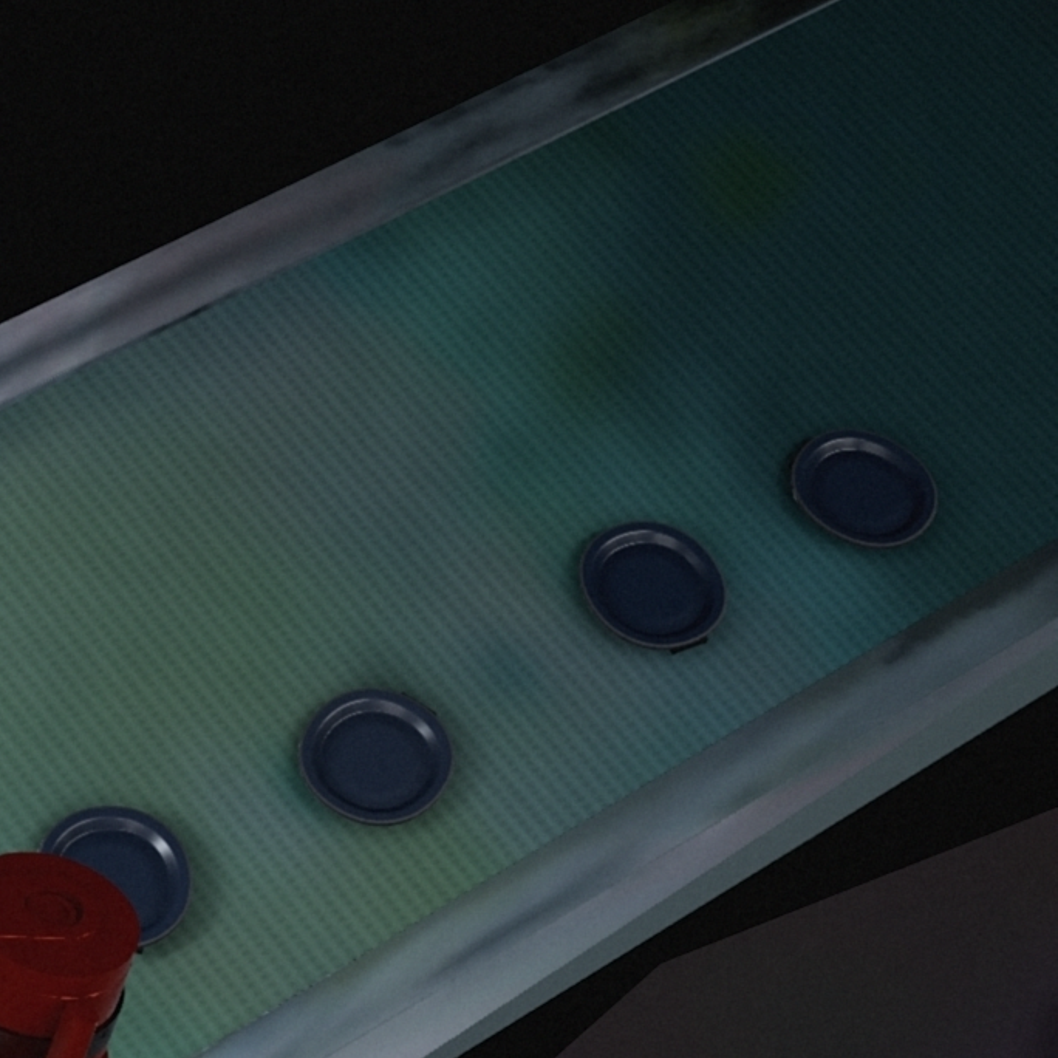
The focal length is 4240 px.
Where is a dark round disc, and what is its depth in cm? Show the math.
Location: (621, 579)
Edges: (589, 543), (715, 627)
Apparent size = sqrt((715 - 589)^2 + (627 - 543)^2) = 151 px
Real size: about 6.8 cm
Depth = focal length * real size / apparent size = 4240 * 6.8 / 151 = 190.9 cm
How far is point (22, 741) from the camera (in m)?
1.785
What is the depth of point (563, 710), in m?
1.840
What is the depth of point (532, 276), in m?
1.985
